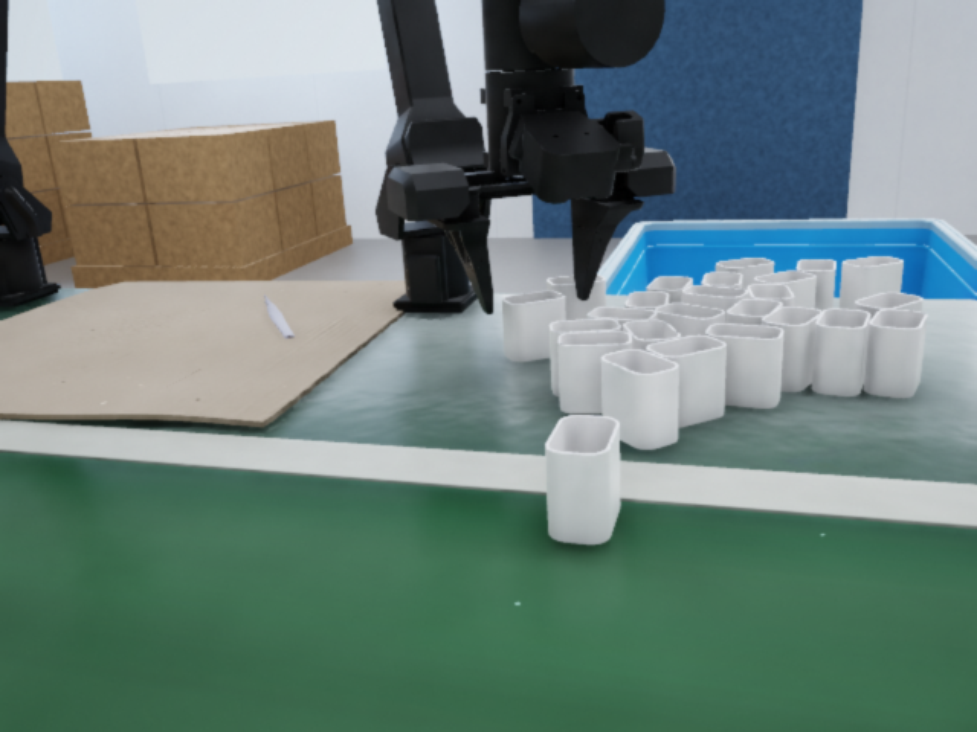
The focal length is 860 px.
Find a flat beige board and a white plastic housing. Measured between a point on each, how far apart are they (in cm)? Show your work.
Flat beige board: at (200, 345), depth ≈ 66.8 cm
White plastic housing: at (521, 310), depth ≈ 58.4 cm
Gap across the image ≈ 24.8 cm
Depth gap = 66.8 - 58.4 = 8.4 cm
Straight-line distance = √(gap across the image² + depth gap²) = √(24.8² + 8.4²) = 26.2 cm
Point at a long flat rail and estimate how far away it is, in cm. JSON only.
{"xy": [333, 461], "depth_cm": 45.4}
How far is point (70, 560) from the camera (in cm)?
37.4
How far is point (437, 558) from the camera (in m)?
0.358
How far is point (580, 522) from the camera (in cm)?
35.8
